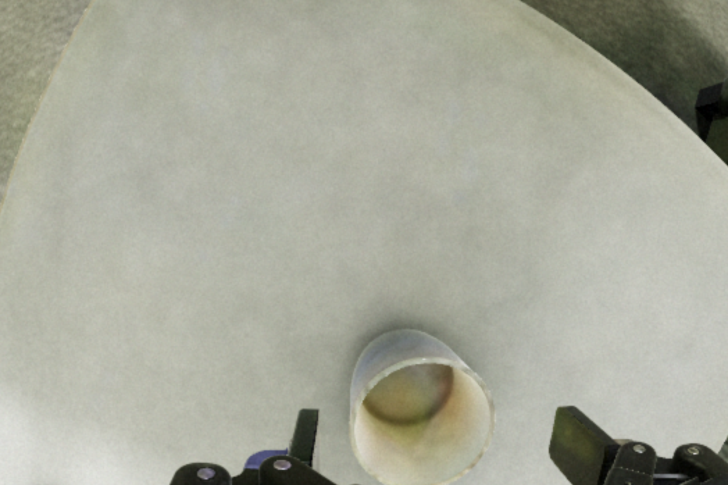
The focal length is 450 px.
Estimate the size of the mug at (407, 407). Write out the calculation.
Actual size ≈ 7.3 cm
Opposite edges: (361, 355), (466, 473)
Apparent size = √((466 − 361)² + (473 − 355)²) = 158 px
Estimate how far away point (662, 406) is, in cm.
25.2
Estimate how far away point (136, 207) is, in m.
0.22
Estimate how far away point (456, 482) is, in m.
0.25
